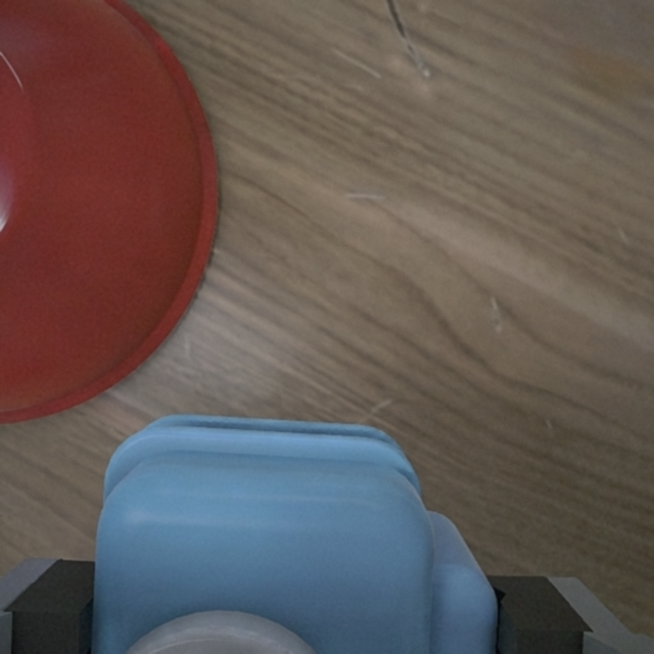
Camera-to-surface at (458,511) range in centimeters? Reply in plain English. Roughly 19.5 centimetres.
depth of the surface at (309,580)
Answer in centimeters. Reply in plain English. About 6.8 centimetres.
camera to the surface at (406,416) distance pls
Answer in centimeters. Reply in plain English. Depth: 19.5 centimetres.
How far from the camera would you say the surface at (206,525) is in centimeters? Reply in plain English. Maybe 6.7 centimetres.
